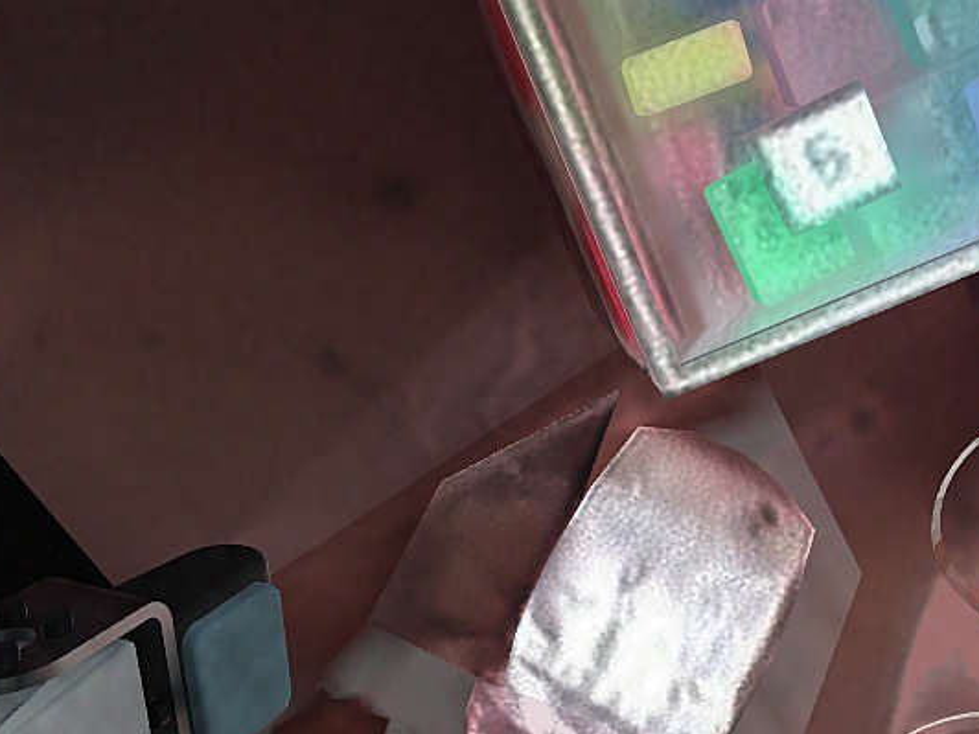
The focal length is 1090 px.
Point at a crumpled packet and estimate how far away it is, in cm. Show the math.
Pixel: (674, 641)
Edge pixels: (522, 617), (735, 725)
Apparent size = sqrt((735 - 522)**2 + (725 - 617)**2) = 239 px
Actual size ~ 9.0 cm
Distance = focal length * actual size / apparent size = 1090 * 9.0 / 239 = 41.0 cm
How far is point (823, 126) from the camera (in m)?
0.228
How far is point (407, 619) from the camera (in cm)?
37.7
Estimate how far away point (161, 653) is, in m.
0.145
